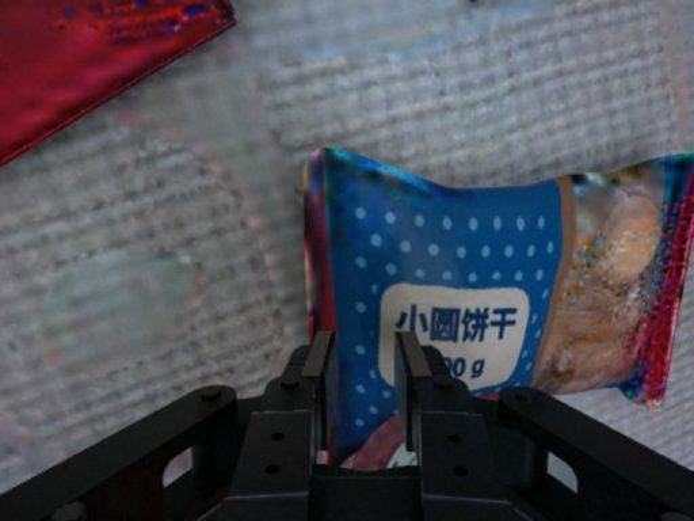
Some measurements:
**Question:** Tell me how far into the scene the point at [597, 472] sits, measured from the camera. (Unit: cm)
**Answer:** Roughly 8 cm

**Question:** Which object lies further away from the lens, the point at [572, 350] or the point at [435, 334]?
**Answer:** The point at [572, 350]

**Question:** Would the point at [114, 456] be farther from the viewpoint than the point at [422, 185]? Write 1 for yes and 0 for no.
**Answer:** 0

